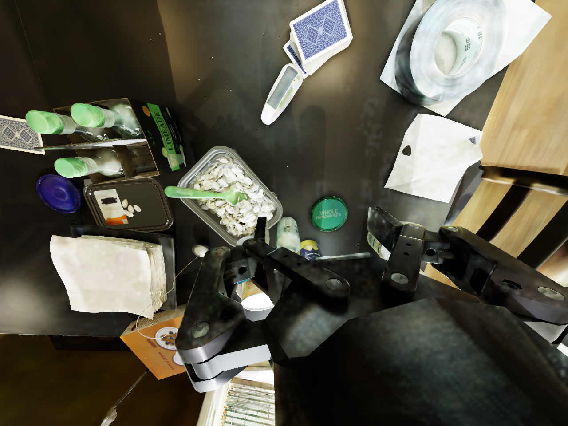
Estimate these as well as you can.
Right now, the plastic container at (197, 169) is 276 millimetres from the gripper tips.
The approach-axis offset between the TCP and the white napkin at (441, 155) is 248 millimetres.
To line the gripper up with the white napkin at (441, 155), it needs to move 324 millimetres to the right.
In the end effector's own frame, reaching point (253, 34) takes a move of 68 millimetres to the left, 229 millimetres up and 276 millimetres forward.
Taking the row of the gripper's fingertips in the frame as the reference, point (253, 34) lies above it.
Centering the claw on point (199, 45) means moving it 166 millimetres to the left and 214 millimetres up.
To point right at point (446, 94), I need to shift 267 millimetres to the right and 131 millimetres up.
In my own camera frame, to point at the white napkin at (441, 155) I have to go up.
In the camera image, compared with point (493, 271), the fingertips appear higher.
